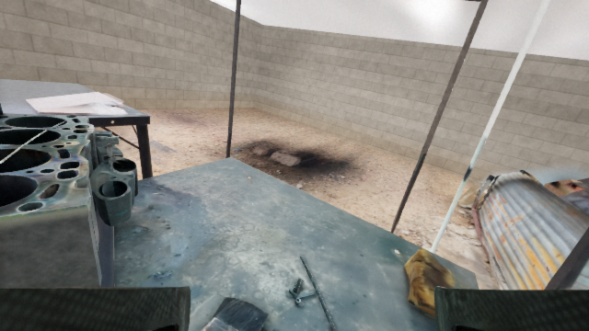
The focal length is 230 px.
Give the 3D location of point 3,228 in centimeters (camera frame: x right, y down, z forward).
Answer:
(-27.1, 5.9, 21.0)

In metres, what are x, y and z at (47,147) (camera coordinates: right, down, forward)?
(-0.362, -0.026, 0.330)

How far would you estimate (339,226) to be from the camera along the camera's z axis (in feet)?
2.34

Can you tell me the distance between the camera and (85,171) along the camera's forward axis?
295 mm

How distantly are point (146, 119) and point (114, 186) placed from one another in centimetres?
112.3

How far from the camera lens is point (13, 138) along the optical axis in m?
0.36

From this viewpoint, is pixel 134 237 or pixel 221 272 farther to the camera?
pixel 134 237

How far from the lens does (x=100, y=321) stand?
0.129 feet

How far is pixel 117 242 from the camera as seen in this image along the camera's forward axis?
19.45 inches

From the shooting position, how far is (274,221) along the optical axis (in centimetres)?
67.4

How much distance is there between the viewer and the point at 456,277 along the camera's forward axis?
60.5 centimetres

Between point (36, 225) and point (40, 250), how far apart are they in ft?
0.10

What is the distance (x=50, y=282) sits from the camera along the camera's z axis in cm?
25.3

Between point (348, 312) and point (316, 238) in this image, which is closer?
point (348, 312)

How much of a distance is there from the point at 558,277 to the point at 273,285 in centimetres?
162.9

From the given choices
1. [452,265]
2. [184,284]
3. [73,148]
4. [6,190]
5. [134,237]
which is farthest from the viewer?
[452,265]

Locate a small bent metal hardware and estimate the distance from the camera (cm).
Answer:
(298, 303), 43.8 cm

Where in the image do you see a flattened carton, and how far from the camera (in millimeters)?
(60, 102), 1223 millimeters

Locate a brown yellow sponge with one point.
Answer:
(421, 287)

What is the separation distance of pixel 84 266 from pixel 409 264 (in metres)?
0.64
